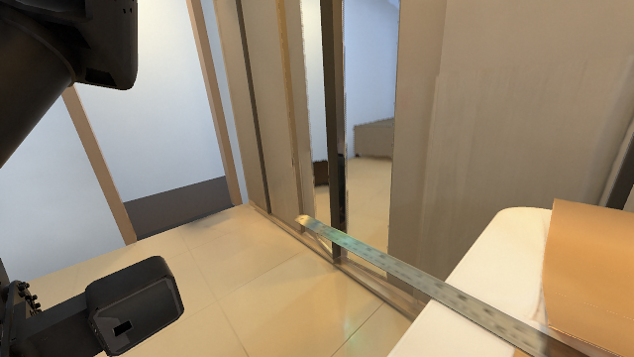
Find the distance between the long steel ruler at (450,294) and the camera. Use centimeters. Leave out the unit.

26.1

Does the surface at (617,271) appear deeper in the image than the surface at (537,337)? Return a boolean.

True

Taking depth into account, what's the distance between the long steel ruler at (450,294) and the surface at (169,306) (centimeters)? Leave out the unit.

28.1

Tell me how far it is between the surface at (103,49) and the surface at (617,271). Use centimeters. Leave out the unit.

63.0

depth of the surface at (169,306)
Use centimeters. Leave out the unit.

16.7

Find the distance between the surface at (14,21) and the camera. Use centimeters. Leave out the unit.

19.6

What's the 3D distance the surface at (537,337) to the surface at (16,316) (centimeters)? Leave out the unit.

39.4

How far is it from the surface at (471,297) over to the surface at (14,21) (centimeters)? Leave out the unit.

51.5

